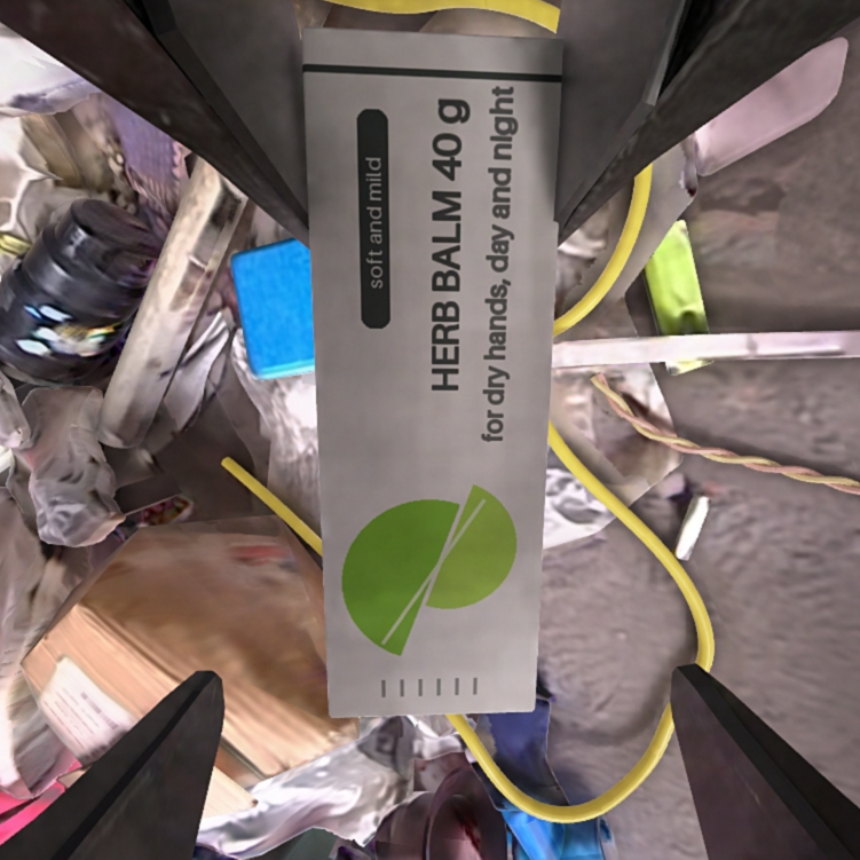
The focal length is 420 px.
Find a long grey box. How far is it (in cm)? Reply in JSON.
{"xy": [425, 458], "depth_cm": 8.4}
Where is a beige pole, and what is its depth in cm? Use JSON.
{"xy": [123, 419], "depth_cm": 29.0}
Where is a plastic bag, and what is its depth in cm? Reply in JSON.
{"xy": [52, 490], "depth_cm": 25.0}
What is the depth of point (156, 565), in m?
0.21
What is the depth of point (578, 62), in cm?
6.6
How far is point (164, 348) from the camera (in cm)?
27.8
